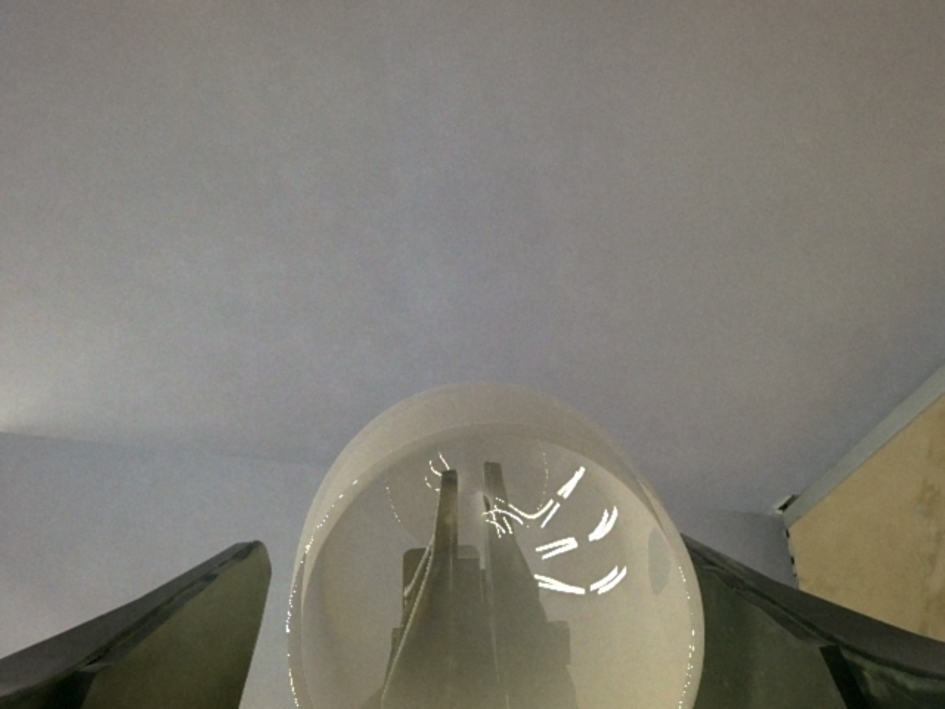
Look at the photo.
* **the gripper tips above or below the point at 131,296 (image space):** Below.
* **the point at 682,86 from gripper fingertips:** 0.292 m.
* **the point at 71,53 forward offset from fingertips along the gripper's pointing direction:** 0.313 m.
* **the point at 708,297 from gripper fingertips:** 0.383 m.
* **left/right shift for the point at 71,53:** Left by 0.208 m.
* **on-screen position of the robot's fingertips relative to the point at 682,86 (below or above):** Below.
